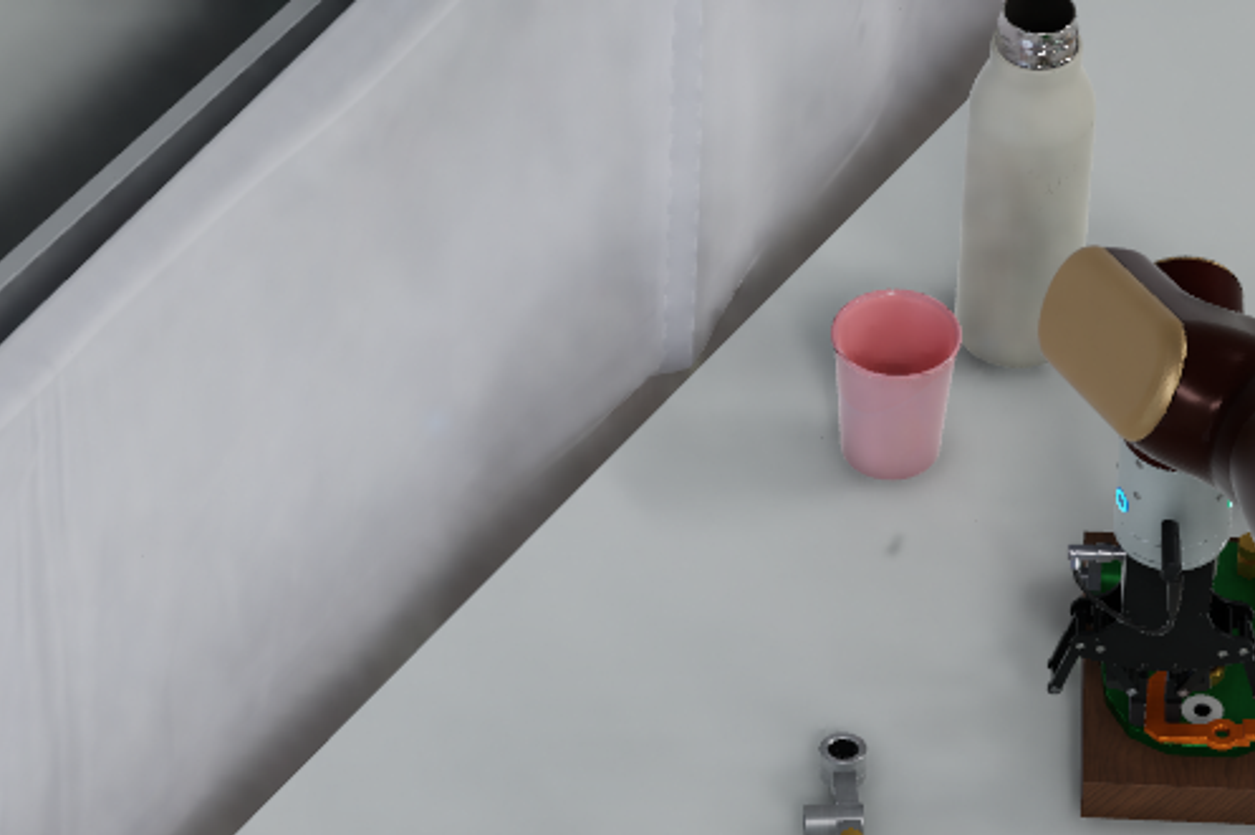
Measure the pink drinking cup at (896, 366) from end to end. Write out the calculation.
True size ≈ 9.9 cm
Endpoints: (896, 290), (896, 478)
Apparent size = 478 − 290 = 188 px
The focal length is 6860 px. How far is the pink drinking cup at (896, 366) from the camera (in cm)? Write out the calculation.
Depth = focal length × true size ÷ apparent size = 6860 × 9.9 ÷ 188 = 361.2 cm
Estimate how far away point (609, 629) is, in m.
3.533
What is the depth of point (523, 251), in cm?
359.4
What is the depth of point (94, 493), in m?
3.314
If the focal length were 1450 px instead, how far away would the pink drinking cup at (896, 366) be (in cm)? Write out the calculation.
Depth = focal length × true size ÷ apparent size = 1450 × 9.9 ÷ 188 = 76.4 cm
